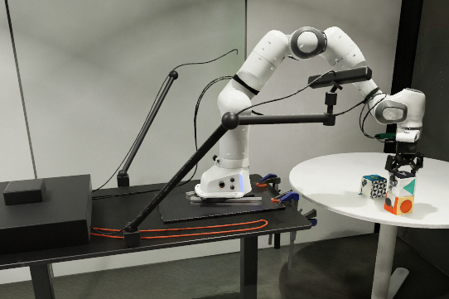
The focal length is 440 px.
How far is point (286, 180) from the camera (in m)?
2.895
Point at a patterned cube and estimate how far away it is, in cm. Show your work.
Position in the image: (374, 188)
Edges: (371, 198), (374, 174)
Span in pixels = sqrt((374 - 371)^2 + (198 - 174)^2) = 24 px
Physical span: about 10.8 cm
Distance = focal length * physical span / span in pixels = 440 * 10.8 / 24 = 198.0 cm
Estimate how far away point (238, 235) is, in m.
1.478
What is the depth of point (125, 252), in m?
1.394
